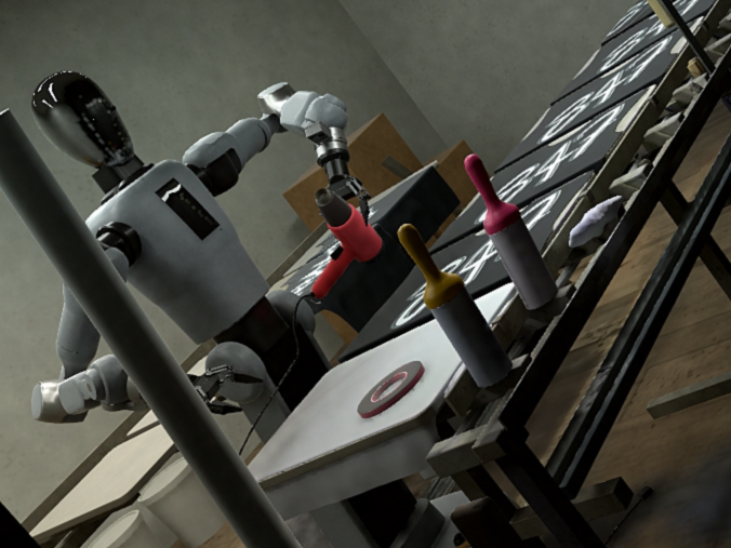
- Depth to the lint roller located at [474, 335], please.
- It's about 1.88 meters away.
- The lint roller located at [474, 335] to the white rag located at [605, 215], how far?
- Roughly 0.48 meters in a straight line.
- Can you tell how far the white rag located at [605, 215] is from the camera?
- The white rag located at [605, 215] sits about 2.22 meters away.
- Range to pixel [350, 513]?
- About 2.75 meters.
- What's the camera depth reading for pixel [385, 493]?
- Depth: 2.84 meters.
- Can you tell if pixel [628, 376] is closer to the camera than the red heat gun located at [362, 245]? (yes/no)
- Yes.
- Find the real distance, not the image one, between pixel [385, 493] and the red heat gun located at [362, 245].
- About 0.61 meters.
